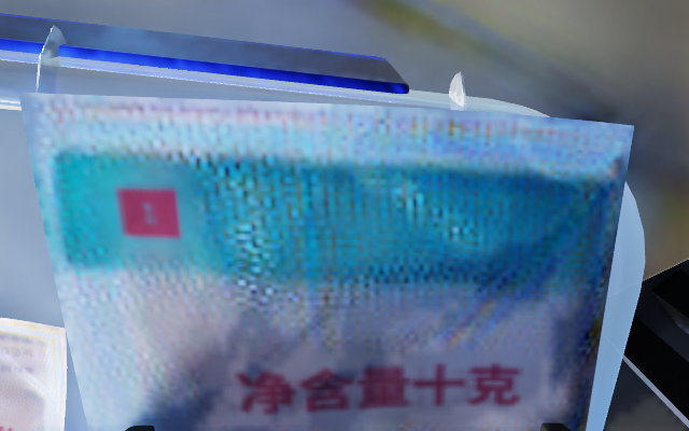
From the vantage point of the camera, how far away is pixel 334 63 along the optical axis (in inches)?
5.86

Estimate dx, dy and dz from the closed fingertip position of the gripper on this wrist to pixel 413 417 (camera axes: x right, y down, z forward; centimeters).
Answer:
(1.1, -0.7, -1.0)

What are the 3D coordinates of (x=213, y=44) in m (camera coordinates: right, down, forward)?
(-0.034, -0.045, 0.154)

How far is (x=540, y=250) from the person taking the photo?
88 millimetres

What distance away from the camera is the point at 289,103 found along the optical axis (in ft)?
0.271

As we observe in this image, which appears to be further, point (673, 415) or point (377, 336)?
point (673, 415)

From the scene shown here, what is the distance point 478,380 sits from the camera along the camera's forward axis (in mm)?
95

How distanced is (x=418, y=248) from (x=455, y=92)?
5.5cm

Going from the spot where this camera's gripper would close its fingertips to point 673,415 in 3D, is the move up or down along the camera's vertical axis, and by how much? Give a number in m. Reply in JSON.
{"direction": "down", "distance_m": 0.277}

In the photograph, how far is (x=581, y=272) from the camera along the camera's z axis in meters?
0.089

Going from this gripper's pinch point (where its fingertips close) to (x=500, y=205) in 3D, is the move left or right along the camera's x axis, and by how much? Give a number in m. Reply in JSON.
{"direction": "right", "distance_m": 0.022}

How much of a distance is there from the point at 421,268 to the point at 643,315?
912 mm

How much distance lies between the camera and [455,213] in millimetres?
87

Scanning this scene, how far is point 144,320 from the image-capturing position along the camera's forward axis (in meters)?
0.089

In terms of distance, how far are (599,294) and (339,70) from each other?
0.254ft

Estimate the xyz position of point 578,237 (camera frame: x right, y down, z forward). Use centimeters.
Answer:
(3.5, 0.3, 8.8)

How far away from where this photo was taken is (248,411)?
93 millimetres

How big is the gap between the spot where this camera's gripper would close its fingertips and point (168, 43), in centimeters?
10.2

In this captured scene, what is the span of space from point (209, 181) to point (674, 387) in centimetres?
79.0

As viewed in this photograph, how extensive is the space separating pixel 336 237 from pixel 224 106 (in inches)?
0.97

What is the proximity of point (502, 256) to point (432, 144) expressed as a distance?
0.020 m

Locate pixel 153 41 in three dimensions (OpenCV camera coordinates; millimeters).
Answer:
(-48, -43, 146)

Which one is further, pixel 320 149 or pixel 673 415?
pixel 673 415

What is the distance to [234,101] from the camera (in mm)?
82
